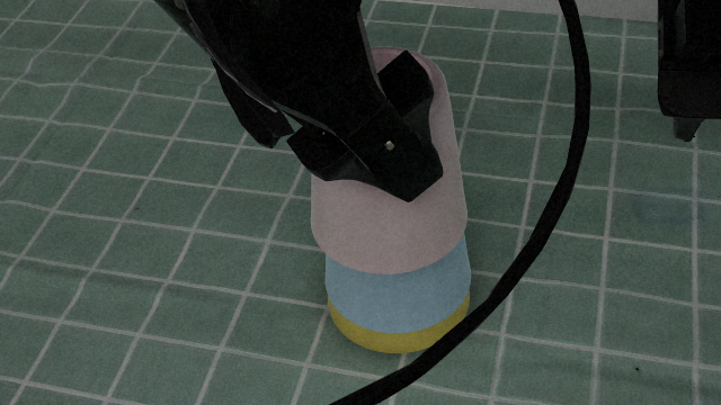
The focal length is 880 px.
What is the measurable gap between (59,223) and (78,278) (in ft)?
0.17

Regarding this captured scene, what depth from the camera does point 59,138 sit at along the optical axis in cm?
59.2

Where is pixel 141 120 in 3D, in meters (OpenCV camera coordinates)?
(-0.150, -0.056, 0.602)

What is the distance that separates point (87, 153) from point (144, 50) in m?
0.12

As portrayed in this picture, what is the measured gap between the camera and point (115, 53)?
26.04 inches

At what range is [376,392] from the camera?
0.21 metres

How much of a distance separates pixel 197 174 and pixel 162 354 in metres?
0.14

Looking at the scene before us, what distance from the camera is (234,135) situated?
584mm

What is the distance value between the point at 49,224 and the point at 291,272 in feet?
0.52

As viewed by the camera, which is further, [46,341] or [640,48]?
[640,48]

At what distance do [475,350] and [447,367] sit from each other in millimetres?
18

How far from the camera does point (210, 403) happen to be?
0.44 meters

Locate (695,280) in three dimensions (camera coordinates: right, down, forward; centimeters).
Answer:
(17.9, 4.2, 46.9)

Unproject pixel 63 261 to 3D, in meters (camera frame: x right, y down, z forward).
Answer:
(-0.173, 0.034, 0.514)

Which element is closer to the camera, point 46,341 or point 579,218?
point 46,341

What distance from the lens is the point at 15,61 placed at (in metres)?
0.66

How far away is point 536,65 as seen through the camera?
2.007 ft

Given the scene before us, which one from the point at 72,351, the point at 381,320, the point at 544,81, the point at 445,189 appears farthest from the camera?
the point at 544,81

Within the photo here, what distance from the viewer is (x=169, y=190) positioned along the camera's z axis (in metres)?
0.55

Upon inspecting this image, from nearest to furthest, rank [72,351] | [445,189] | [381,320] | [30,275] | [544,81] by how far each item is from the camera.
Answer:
[445,189] < [381,320] < [72,351] < [30,275] < [544,81]

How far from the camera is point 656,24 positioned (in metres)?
0.63

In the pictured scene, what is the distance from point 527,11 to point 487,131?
14.6 centimetres

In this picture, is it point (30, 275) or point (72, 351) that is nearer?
point (72, 351)
